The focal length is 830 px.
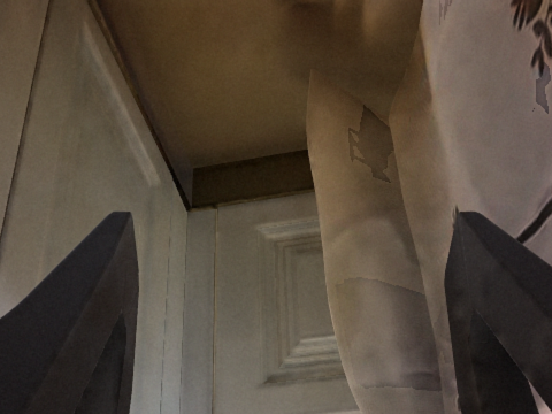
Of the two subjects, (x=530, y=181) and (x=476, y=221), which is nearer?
(x=476, y=221)

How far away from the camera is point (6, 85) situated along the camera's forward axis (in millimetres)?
625

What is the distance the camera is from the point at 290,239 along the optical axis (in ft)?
3.487

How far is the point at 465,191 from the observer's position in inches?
17.67

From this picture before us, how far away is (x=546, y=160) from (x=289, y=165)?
77.7cm

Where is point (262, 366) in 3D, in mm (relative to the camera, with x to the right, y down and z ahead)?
(-15, 183, 961)

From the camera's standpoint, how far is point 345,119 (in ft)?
2.269

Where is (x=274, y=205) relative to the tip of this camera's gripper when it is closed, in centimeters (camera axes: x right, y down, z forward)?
(-0.5, -0.8, 97.3)

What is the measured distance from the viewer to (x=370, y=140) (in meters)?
0.661

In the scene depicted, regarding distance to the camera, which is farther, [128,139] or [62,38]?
[128,139]

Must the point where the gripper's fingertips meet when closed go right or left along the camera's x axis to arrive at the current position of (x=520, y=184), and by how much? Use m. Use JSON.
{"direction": "right", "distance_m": 0.107}

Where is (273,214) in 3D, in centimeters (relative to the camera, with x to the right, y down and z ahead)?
(-0.4, 1.0, 108.7)

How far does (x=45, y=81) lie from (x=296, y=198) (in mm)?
462

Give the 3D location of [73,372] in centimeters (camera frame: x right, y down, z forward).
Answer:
(-2.0, 1.7, 8.3)

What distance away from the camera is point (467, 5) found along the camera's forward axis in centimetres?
45.3

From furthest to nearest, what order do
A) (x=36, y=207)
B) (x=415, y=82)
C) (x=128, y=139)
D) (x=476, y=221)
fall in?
(x=128, y=139) > (x=36, y=207) > (x=415, y=82) > (x=476, y=221)

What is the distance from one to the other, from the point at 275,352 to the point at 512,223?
24.34 inches

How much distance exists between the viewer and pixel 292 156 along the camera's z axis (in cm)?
113.0

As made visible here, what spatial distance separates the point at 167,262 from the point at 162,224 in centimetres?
4.5

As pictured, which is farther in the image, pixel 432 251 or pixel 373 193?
pixel 373 193

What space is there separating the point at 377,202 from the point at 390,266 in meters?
0.049

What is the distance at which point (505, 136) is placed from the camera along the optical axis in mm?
390

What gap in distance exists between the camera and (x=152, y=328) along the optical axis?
34.95 inches

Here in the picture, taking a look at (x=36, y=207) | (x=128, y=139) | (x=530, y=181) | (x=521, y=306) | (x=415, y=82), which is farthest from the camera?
(x=128, y=139)

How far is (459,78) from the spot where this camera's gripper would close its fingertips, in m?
0.340

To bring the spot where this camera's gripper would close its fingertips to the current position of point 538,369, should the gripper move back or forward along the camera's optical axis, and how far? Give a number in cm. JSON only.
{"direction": "back", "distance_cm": 3.4}

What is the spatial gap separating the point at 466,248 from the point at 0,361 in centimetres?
6.5
